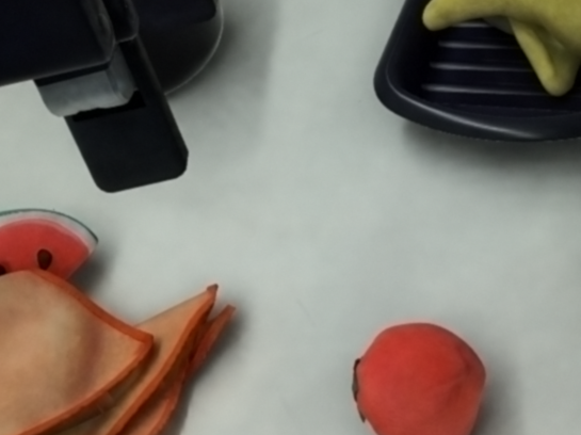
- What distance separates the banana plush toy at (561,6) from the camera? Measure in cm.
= 60.2
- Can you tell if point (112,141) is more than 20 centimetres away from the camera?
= yes
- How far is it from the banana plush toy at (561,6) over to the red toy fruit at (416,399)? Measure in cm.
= 22.3
